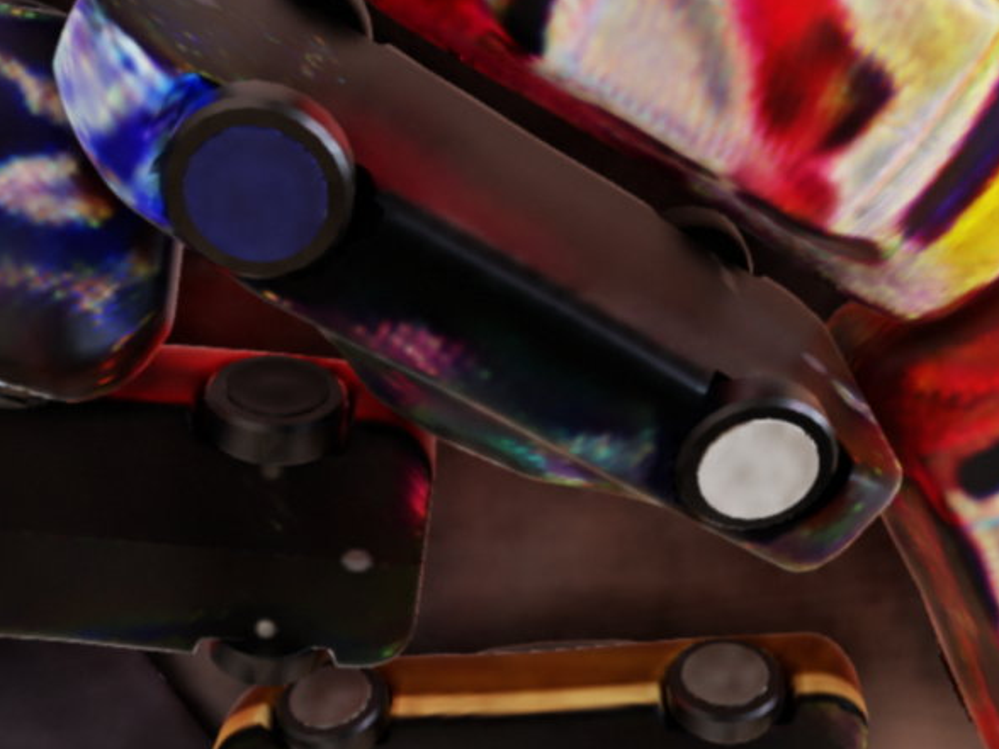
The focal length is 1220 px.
- depth reading for the dark toy car at [620, 316]: 8.4 cm
- the dark toy car at [620, 316] real-world length: 6.4 cm
